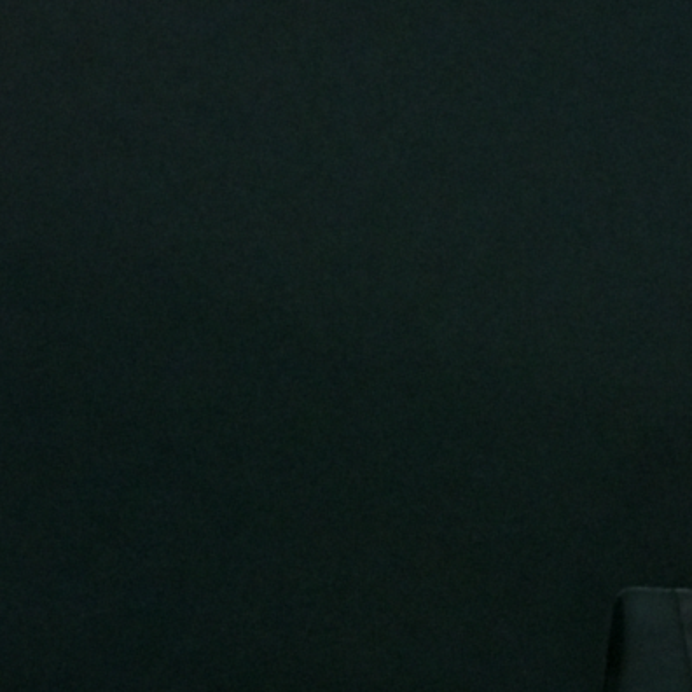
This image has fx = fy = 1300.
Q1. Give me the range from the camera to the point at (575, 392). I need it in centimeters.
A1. 20.9 cm

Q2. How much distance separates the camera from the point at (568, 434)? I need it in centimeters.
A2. 20.8 cm

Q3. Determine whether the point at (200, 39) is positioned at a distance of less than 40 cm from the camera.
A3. yes

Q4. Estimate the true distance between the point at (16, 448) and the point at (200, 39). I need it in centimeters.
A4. 6.9 cm

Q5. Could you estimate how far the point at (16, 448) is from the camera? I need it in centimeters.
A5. 18.7 cm

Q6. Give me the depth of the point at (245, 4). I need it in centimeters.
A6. 20.8 cm

